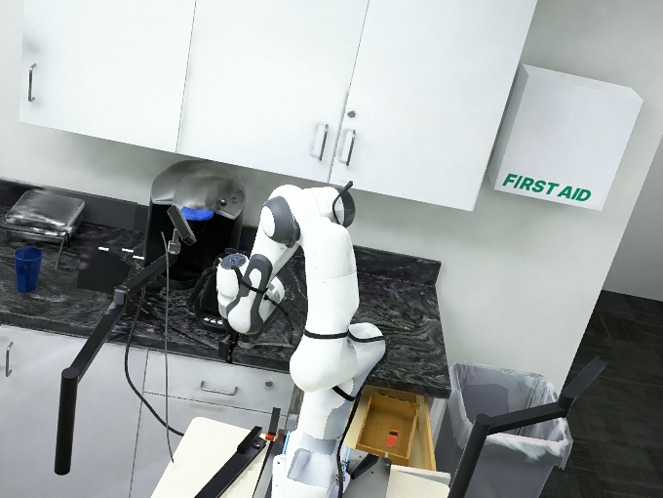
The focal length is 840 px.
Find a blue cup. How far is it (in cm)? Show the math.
Location: (24, 255)
Endpoints: (28, 247), (28, 292)
Apparent span = 292 - 247 = 45 px
Actual span: about 13.5 cm
Distance = focal length * actual span / apparent span = 840 * 13.5 / 45 = 252.0 cm
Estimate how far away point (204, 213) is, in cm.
257.8
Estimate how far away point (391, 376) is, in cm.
252.9
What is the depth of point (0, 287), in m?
2.490
